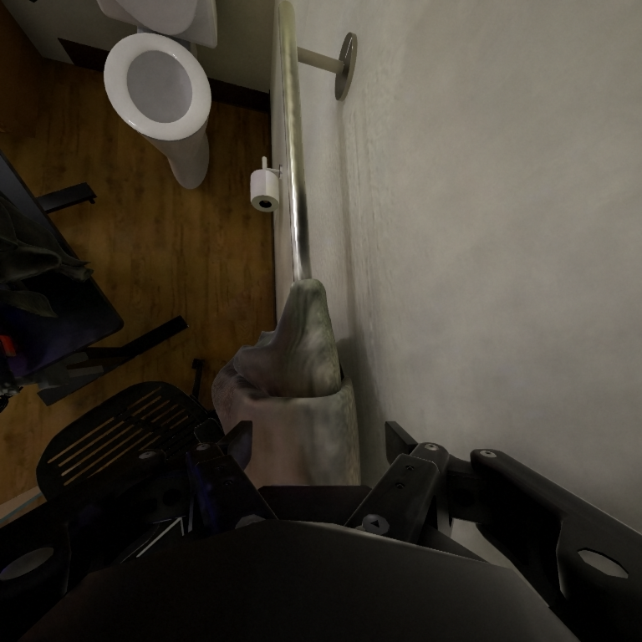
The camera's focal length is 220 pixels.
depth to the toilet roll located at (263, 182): 82 centimetres
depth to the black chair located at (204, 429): 52 centimetres
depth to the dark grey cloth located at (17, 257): 34 centimetres
